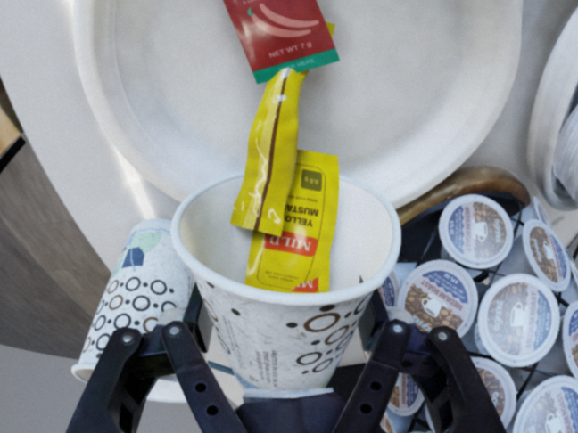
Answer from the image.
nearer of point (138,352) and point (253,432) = point (253,432)
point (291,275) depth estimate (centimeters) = 15
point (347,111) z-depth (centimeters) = 15
